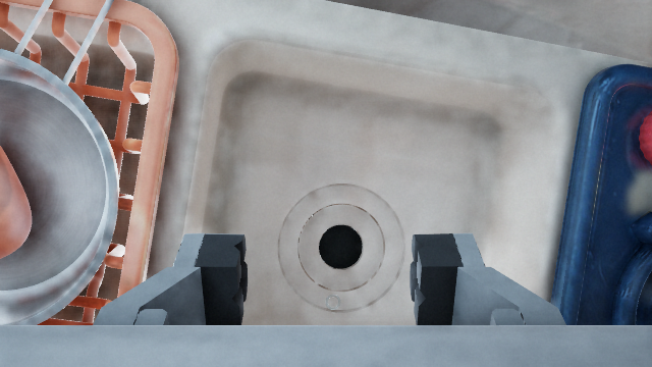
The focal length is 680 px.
Estimate the camera's range to the orange dish rack at [147, 22]. (in mm) Just the number. Answer: 229
the camera and point [475, 166] less than 700 millimeters apart? Answer: Yes.
How much more depth does point [404, 119] have than point [215, 17] in mm? Just the number. Answer: 64
Can you estimate how far the orange dish rack at [147, 22] is from point [512, 9] in mm? Just the number. Answer: 209
distance from point [475, 166] to point [35, 211] in mm? Just the number. Answer: 184
Is point [615, 62] or is point [512, 9] the farther one from the camera? Answer: point [512, 9]
